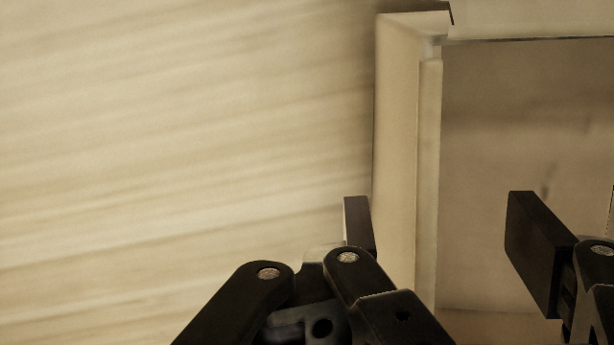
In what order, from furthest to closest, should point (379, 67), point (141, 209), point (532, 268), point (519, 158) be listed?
point (141, 209)
point (519, 158)
point (379, 67)
point (532, 268)

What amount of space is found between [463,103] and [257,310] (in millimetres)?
183

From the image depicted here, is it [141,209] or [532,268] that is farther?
[141,209]

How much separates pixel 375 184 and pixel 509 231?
10.6cm

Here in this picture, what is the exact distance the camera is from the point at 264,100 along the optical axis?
10.26 inches

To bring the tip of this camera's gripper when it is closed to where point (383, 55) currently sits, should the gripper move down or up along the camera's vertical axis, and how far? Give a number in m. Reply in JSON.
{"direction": "up", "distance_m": 0.065}

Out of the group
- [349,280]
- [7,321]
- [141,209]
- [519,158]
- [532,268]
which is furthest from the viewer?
[7,321]

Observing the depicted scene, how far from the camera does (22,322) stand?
1.020 ft

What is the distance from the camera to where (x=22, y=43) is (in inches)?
10.03

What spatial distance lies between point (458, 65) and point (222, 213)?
141mm

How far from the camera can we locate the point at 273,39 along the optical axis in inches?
9.86

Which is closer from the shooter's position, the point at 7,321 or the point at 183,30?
the point at 183,30

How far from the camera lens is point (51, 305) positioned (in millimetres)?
306

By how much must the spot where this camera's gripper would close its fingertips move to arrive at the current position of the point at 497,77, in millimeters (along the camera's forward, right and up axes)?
(80, 49, 60)

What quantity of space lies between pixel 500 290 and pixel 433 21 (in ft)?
0.538

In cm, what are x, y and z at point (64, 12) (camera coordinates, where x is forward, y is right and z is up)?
(24.9, -11.4, 7.5)

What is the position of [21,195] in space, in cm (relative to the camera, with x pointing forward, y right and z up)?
(28.3, -15.3, -1.3)

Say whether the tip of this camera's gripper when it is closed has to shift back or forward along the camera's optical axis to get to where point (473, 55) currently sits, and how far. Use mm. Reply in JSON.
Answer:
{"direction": "forward", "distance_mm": 78}

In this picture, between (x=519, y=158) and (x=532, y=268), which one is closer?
(x=532, y=268)

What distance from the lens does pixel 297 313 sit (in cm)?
11.7

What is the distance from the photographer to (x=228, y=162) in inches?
10.72

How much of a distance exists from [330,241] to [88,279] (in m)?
0.139

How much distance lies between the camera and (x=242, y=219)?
28.3 cm

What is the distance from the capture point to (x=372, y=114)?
0.857ft

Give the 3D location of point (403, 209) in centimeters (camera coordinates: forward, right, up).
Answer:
(18.7, 3.4, -1.3)

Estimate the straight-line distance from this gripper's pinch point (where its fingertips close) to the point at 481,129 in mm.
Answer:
106

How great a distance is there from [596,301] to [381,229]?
0.153 meters
